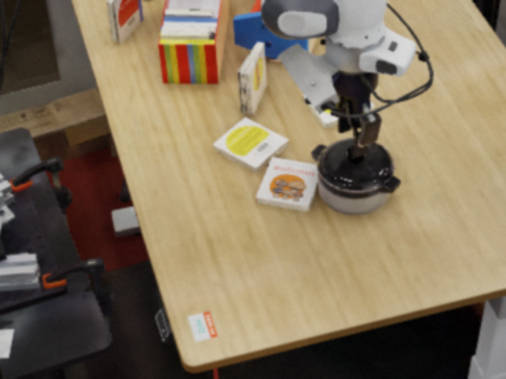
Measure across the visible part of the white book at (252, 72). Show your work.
True span ≈ 11.9 cm
Opposite edges: (252, 49), (252, 115)
Span in the image = 115 - 49 = 66 px
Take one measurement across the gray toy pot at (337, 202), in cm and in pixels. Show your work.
True span ≈ 11.3 cm
Opposite edges: (320, 194), (390, 195)
Span in the image = √((390 - 320)² + (195 - 194)²) = 70 px
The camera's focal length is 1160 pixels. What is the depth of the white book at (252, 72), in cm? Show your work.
Distance = focal length · true span / span in the image = 1160 · 11.9 / 66 = 209.2 cm
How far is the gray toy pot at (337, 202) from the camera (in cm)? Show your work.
Distance = focal length · true span / span in the image = 1160 · 11.3 / 70 = 187.3 cm
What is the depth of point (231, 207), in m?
1.922
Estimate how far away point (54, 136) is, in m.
3.238
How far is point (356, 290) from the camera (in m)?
1.779
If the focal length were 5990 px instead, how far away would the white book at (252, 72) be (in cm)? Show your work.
Distance = focal length · true span / span in the image = 5990 · 11.9 / 66 = 1080.0 cm
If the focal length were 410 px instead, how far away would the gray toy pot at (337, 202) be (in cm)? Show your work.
Distance = focal length · true span / span in the image = 410 · 11.3 / 70 = 66.2 cm
